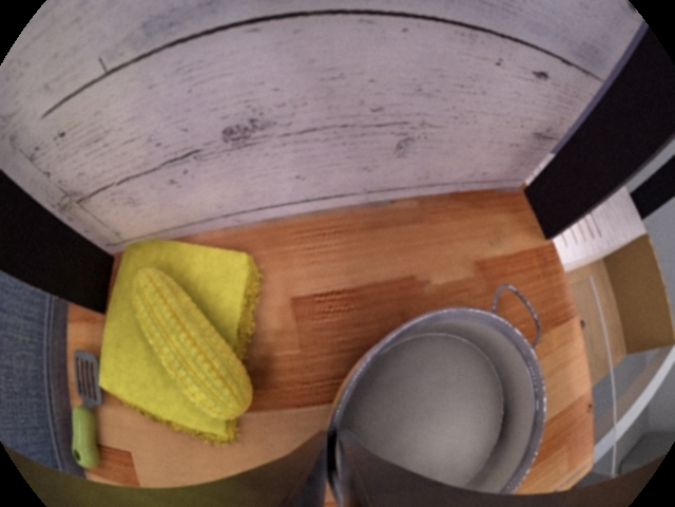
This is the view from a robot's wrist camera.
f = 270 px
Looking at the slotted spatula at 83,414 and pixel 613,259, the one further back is pixel 613,259.
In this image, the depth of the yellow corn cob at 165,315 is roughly 0.104 m.
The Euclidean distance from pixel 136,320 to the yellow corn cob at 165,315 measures 0.051 m.
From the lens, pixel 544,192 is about 0.157 m away.
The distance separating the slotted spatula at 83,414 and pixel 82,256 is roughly 0.107 m.
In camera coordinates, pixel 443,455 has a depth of 0.091 m.
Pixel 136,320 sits 0.128 m from the camera.
